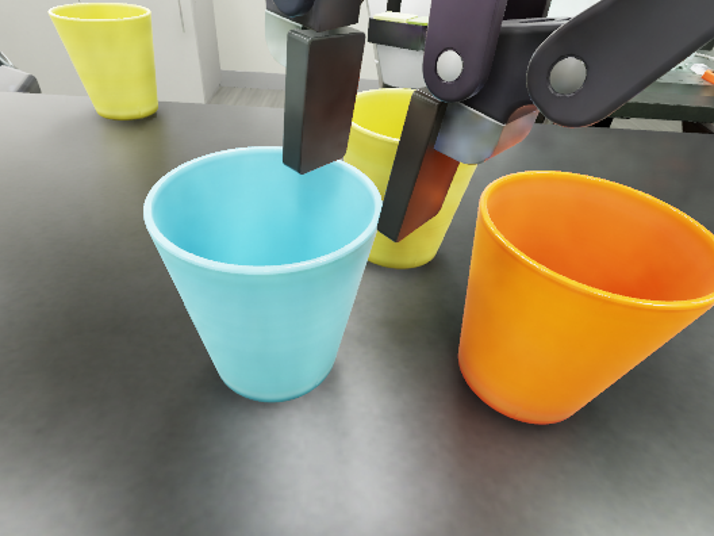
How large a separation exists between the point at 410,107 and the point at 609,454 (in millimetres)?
165

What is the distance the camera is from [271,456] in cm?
15.6

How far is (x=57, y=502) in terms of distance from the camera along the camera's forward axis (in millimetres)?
136

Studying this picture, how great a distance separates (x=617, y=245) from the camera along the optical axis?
0.176m

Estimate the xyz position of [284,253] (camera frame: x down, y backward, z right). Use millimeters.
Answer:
(-7, -193, -35)

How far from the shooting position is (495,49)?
0.230 feet

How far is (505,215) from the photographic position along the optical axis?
0.581 ft

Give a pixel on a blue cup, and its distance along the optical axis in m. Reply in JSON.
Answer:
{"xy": [240, 213], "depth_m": 0.176}

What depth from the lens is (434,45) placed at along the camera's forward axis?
7.2 centimetres

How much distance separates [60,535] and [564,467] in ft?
0.589

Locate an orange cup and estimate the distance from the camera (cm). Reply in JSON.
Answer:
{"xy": [624, 279], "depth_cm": 17.6}

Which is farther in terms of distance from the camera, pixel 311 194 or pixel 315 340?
pixel 311 194

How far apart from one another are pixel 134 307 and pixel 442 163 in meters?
0.177

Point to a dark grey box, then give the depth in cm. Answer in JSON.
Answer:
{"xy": [406, 39], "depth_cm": 58.7}

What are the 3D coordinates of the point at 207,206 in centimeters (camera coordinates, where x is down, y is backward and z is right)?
(-2.5, -16.4, -6.1)

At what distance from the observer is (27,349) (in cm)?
18.0

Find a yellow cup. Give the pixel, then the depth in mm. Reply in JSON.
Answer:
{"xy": [114, 42], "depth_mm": 329}

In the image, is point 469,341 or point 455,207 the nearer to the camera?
point 469,341

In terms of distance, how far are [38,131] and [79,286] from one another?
224mm

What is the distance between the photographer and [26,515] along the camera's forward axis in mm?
133

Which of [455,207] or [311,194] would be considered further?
[455,207]
